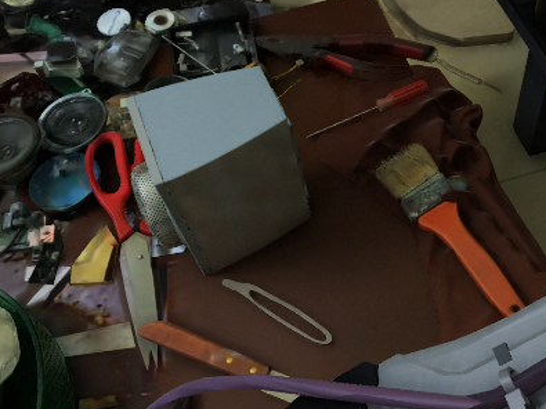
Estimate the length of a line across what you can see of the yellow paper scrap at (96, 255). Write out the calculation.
Physical size ≈ 3.6 cm
Edges: (81, 253), (116, 259)
Size in pixels = sqrt((116 - 81)^2 + (259 - 253)^2) = 36 px
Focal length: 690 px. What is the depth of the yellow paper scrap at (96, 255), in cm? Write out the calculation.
Depth = focal length * physical size / size in pixels = 690 * 3.6 / 36 = 69.0 cm
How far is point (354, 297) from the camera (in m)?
0.629
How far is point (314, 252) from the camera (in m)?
0.659
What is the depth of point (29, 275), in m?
0.663
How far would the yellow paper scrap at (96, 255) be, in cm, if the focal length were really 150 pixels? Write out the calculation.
Depth = focal length * physical size / size in pixels = 150 * 3.6 / 36 = 15.0 cm
